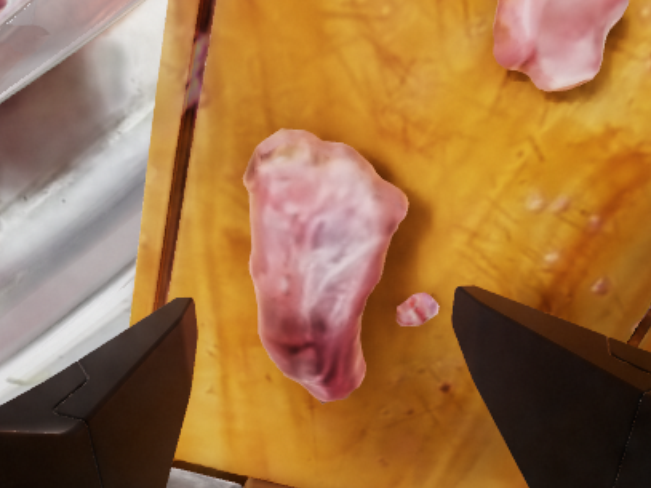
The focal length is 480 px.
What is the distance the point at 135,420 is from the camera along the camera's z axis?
0.233ft

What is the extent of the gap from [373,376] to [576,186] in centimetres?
8.8

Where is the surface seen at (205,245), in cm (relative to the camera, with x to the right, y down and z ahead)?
(-3.8, 0.1, 15.0)

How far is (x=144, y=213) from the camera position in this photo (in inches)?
5.72

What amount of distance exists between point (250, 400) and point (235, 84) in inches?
4.28

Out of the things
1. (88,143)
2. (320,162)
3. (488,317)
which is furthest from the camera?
(88,143)

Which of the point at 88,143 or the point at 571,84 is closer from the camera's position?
the point at 571,84

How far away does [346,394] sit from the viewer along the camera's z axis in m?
0.142

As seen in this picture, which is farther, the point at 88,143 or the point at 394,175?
the point at 88,143

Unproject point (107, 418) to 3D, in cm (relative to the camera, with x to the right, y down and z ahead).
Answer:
(-2.9, 2.3, 6.2)

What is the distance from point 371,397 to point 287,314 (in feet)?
0.206

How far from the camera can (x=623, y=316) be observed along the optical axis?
0.535 ft

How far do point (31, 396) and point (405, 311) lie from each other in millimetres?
113

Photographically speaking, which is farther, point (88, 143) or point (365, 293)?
point (88, 143)

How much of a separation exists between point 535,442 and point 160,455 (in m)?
0.065

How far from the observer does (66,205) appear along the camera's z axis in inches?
11.44

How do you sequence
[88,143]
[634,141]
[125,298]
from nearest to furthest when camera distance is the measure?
[634,141] → [125,298] → [88,143]

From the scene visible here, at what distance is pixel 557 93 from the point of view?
0.137 metres

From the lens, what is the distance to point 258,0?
125mm

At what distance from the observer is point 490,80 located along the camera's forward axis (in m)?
0.135

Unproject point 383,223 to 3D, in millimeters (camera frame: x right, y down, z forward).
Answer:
(14, -5, 121)

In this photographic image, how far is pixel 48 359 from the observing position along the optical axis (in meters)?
0.183

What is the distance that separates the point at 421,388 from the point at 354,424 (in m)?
0.028
